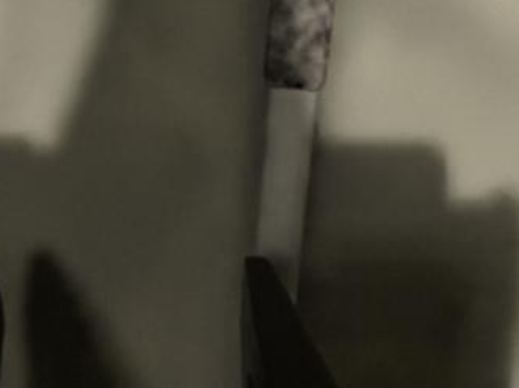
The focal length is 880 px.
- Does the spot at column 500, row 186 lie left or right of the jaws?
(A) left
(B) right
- B
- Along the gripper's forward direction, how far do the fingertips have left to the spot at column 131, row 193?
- 17 mm
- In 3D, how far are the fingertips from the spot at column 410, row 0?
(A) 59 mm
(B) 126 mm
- A
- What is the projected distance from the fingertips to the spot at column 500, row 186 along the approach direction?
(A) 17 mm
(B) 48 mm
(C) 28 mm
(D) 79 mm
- A
